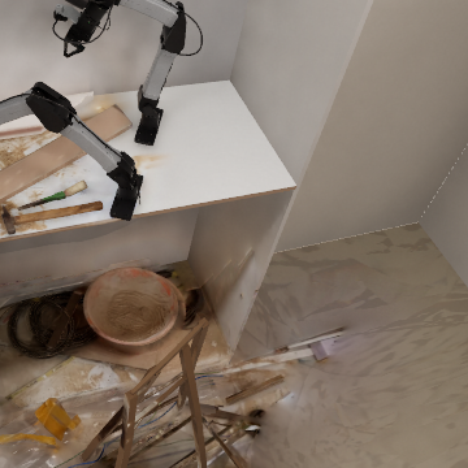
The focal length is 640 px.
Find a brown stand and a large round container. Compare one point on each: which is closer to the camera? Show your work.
Brown stand: pixel (187, 352), depth ~ 211.3 cm
Large round container: pixel (117, 306), depth ~ 315.1 cm
Depths: 211.3 < 315.1
Closer to the camera: brown stand
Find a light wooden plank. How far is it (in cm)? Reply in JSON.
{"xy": [55, 152], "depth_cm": 212.0}
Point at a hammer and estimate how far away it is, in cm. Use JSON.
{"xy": [37, 215], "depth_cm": 193.4}
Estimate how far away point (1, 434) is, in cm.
267.7
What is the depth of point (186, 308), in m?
3.200
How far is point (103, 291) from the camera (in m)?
3.116
